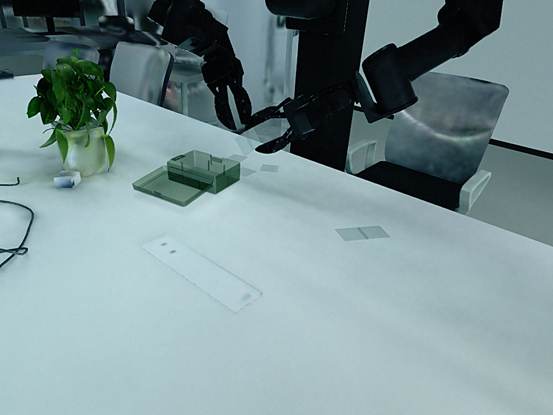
range to the green potted plant near (66, 89) (millimetres): 922
the surface at (335, 129) range from camera (millimetres): 1364
distance the small block near (68, 182) to the green potted plant near (66, 89) (millimetres): 221
